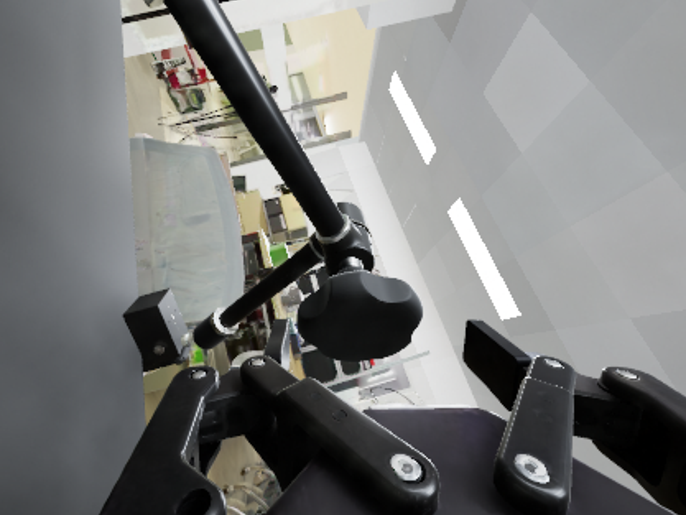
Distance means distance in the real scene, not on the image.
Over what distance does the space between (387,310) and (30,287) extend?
0.777 ft

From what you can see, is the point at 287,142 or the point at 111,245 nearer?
the point at 287,142

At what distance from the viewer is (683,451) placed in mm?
91

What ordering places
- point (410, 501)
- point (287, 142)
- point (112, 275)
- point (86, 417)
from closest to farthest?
point (410, 501) → point (287, 142) → point (86, 417) → point (112, 275)

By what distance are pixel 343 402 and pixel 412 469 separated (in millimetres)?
23

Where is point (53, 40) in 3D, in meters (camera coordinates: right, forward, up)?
(-0.298, 0.266, 0.221)

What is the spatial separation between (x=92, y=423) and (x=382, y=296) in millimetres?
241

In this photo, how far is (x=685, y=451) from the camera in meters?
0.091

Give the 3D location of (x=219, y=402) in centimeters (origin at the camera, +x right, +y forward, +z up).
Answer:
(-4.1, 9.5, -4.5)

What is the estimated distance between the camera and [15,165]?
0.193m

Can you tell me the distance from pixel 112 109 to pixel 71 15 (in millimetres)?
103

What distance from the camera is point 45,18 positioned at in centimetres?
26.1

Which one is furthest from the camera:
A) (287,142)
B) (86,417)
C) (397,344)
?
(86,417)

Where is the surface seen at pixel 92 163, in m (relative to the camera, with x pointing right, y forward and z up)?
(-0.269, 0.289, 0.100)

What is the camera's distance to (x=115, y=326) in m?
0.270

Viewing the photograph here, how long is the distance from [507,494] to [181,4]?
0.590ft

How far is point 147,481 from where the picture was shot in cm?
6.1

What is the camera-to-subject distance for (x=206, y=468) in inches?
3.54

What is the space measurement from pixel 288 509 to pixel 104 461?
259mm

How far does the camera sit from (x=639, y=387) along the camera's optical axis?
0.345ft

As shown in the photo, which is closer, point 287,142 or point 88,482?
point 287,142

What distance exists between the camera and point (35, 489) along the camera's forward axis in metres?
0.164

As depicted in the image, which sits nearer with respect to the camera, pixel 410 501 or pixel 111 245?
pixel 410 501
